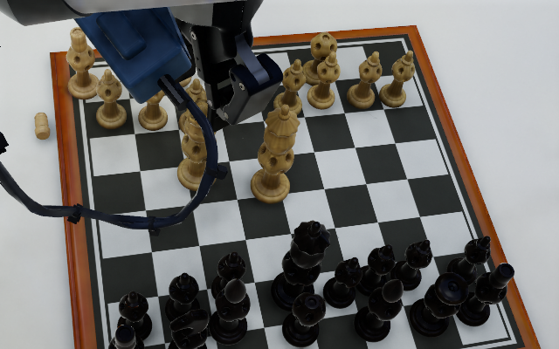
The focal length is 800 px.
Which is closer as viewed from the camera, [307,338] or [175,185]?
[307,338]

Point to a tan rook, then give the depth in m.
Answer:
(78, 50), 0.681 m

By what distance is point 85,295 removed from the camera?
632 mm

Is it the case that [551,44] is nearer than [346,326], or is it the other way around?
[346,326]

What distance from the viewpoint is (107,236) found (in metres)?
0.661

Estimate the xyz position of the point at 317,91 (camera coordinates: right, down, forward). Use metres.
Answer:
(0.036, -0.079, 0.751)

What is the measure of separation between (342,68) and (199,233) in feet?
0.765

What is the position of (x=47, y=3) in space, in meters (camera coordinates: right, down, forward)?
(-0.088, -0.065, 0.301)

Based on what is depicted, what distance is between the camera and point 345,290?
642mm

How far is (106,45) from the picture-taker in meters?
0.404

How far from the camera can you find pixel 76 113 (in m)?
0.721

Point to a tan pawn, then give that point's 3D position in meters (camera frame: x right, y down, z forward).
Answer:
(370, 71), at (0.083, -0.093, 0.726)

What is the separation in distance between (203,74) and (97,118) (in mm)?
215

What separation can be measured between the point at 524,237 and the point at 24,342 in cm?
44.3

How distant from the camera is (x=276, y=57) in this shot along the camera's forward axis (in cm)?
78.6

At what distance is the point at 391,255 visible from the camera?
2.038ft

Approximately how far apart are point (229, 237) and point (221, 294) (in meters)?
0.091

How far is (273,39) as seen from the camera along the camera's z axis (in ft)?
2.615

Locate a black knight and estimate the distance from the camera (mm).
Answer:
(433, 316), 639 mm

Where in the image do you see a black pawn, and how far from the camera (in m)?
(348, 269), 0.612 m

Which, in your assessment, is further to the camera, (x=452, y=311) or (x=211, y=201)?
(x=211, y=201)
